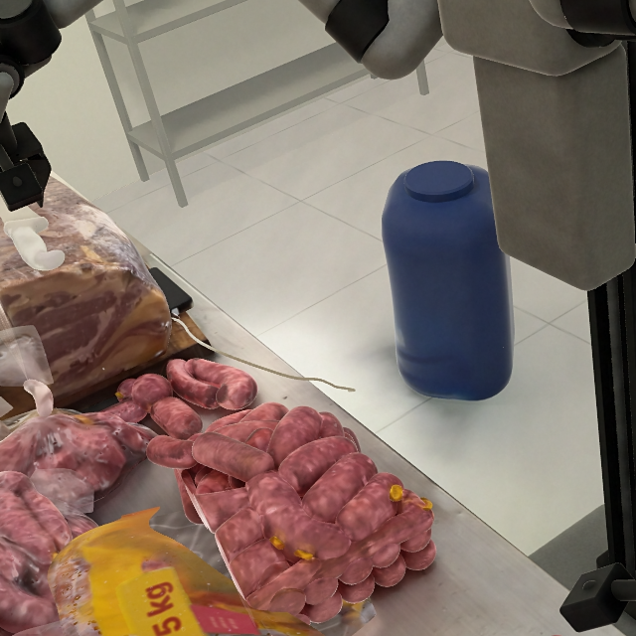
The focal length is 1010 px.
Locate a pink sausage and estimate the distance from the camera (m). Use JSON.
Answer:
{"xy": [238, 391], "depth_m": 1.290}

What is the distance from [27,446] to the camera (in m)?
1.169

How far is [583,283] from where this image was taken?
1.185 meters

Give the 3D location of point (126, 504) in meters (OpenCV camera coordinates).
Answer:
(-0.226, 0.221, 1.200)

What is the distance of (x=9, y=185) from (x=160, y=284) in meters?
0.433

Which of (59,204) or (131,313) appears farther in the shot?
(59,204)

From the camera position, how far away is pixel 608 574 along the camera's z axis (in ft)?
2.324

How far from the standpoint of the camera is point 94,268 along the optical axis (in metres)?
1.310

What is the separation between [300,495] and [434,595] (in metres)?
0.164

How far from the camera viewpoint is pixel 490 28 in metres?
1.061

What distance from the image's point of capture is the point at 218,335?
1466mm

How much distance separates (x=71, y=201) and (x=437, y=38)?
584 mm

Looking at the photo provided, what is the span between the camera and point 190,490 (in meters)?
1.082

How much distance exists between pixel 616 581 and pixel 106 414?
717 millimetres

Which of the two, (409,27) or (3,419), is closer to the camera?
(409,27)

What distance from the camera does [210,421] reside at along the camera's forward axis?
1299 mm

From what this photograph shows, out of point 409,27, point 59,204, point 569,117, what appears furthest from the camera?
point 59,204

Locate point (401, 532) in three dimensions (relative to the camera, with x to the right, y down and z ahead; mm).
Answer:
(81, 205, 972)
